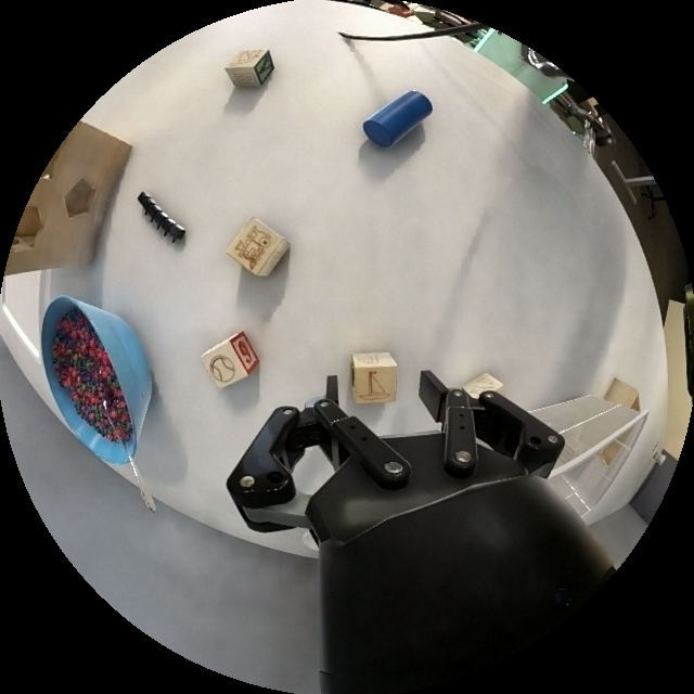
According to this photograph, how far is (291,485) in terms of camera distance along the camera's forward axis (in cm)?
7.0

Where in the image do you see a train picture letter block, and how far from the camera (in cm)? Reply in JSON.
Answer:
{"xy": [252, 254], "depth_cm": 14.1}

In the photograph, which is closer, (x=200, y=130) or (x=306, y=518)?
(x=306, y=518)

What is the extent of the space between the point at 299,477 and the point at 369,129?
33.0 cm

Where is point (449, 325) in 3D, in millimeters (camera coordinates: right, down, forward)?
(87, -18, 193)

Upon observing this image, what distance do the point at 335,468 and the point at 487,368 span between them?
0.179 metres

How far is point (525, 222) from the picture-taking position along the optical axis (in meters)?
0.167

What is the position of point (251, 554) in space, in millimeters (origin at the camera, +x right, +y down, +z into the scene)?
(-150, 325, 258)

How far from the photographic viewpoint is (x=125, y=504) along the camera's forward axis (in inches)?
7.91

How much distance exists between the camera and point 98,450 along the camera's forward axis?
14.7 cm

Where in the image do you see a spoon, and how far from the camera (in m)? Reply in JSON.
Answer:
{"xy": [151, 509], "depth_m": 0.088}

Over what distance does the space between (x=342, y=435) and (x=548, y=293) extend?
0.828ft

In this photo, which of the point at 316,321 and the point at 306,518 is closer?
the point at 306,518

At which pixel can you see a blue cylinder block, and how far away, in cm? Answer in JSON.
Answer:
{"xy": [386, 123], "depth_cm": 11.7}

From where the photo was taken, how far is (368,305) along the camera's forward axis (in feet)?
0.606

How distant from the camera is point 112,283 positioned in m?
0.160

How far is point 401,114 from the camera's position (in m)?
0.115

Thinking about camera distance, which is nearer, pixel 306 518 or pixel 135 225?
pixel 306 518

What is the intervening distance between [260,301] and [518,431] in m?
0.190

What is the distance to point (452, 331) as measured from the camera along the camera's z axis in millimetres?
195
